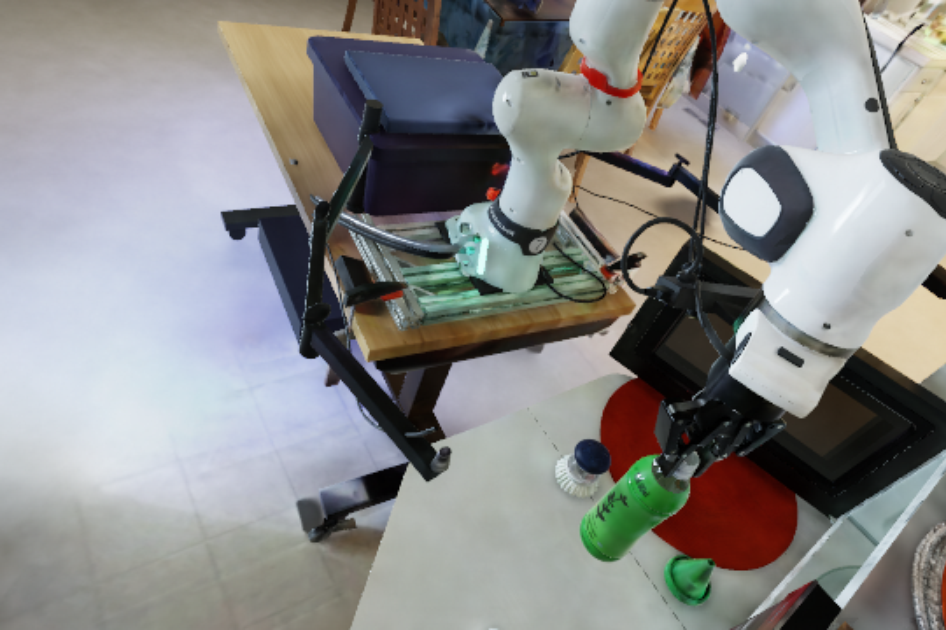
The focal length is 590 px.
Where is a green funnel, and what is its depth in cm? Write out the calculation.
Position in the image: (678, 576)
Opposite edges: (664, 577), (710, 583)
Size in the image = sqrt((710 - 664)^2 + (583 - 577)^2) = 46 px
Actual size ≈ 6.3 cm
Distance from the camera = focal length * actual size / size in the image = 590 * 6.3 / 46 = 80.8 cm
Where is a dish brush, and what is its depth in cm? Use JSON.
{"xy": [593, 462], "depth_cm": 87.5}
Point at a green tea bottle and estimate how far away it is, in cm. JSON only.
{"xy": [628, 525], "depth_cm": 67.1}
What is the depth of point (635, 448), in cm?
101.5
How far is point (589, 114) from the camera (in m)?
0.88
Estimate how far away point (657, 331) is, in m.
1.04
